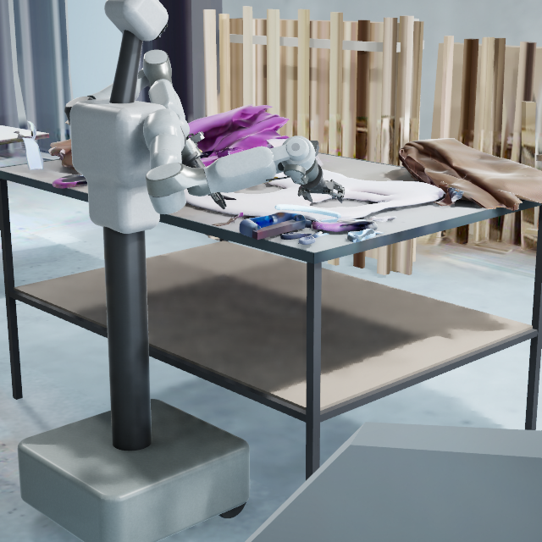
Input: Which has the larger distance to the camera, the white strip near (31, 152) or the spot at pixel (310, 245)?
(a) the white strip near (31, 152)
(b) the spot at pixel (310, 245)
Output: a
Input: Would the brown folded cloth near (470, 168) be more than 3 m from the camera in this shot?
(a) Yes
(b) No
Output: a
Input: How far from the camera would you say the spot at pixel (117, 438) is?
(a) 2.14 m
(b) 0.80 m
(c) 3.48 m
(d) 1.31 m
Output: c
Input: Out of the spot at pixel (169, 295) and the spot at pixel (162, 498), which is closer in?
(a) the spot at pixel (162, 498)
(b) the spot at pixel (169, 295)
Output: a
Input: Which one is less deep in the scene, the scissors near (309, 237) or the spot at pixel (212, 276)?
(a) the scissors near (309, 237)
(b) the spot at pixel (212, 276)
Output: a
